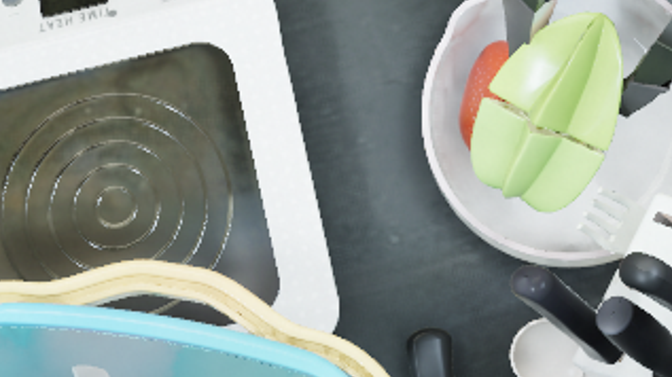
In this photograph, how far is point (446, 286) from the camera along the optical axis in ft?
4.107

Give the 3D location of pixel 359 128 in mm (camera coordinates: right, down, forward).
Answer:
(9, -24, 1269)

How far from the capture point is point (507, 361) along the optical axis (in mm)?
1243

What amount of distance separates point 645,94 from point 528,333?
0.323 feet

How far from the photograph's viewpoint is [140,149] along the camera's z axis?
123.8 cm

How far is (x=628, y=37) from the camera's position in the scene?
4.142 feet

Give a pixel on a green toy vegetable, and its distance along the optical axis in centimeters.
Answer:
(590, 75), 117.8 centimeters

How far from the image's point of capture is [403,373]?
124.6 cm

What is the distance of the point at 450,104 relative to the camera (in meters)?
1.259

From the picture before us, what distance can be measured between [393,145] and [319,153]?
30 millimetres

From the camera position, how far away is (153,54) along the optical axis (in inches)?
49.06

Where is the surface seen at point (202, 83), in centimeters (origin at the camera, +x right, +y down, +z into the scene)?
(-5.2, -4.1, 124.2)

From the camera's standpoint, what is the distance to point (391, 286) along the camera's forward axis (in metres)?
1.254

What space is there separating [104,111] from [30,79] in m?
0.032
